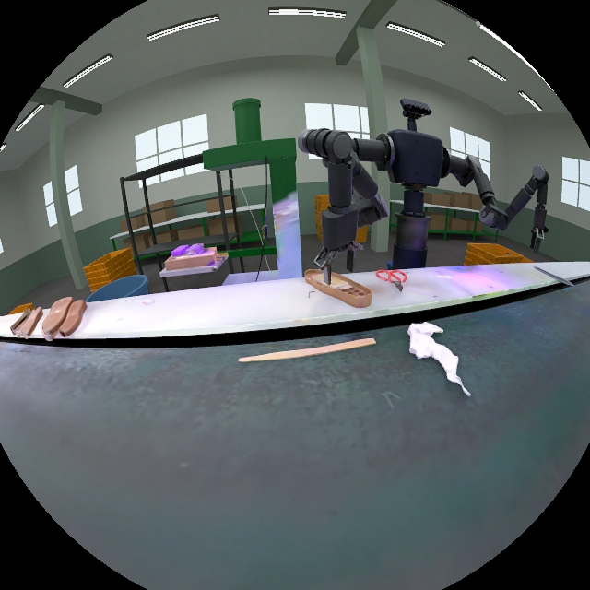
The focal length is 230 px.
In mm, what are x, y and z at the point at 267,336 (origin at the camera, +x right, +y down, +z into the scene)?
(-68, 104, 556)

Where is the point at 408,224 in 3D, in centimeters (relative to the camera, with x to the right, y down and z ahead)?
(51.8, -32.1, 91.1)

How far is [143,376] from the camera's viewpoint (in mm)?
422

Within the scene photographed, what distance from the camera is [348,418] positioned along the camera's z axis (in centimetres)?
33.1

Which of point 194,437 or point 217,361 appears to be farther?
point 217,361

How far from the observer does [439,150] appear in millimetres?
722

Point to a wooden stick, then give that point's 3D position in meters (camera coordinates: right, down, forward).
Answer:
[320, 349], at (0.056, 0.120, 0.486)

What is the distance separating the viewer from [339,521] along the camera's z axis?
0.18 meters

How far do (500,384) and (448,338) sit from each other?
0.608 ft

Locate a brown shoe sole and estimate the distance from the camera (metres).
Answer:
(355, 289), 0.602 metres

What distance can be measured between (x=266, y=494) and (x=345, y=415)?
0.18 metres

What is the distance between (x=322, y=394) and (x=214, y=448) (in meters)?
0.21

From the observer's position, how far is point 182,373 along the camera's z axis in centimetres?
43.8

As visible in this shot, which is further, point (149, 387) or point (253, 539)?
point (149, 387)

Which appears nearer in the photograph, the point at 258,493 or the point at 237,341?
the point at 258,493

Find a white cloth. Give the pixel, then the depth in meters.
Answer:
(419, 344), 0.442 meters

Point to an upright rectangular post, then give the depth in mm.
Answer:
(287, 262), 849 mm

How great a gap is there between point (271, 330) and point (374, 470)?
15.25 inches

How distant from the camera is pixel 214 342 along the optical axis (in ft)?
1.79

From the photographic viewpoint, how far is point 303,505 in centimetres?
20.5

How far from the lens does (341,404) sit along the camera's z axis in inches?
14.13
